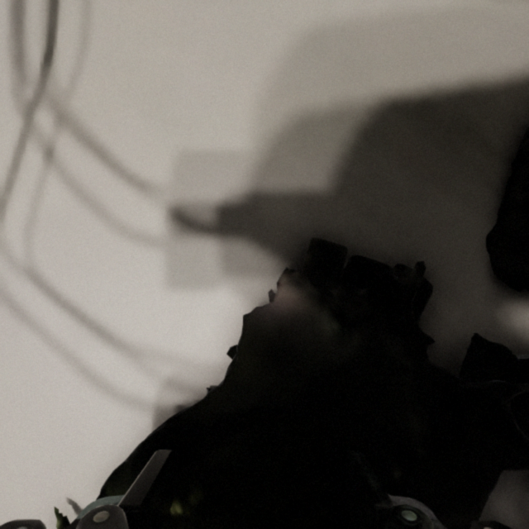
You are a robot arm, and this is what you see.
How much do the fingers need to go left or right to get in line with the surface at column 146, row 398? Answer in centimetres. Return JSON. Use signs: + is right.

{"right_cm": -5.7}

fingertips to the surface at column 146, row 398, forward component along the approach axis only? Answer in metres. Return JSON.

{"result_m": 0.023}

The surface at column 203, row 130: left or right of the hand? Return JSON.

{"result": "left"}

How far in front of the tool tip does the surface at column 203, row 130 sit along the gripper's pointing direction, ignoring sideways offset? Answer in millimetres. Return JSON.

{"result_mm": 24}

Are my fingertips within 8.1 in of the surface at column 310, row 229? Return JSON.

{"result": true}

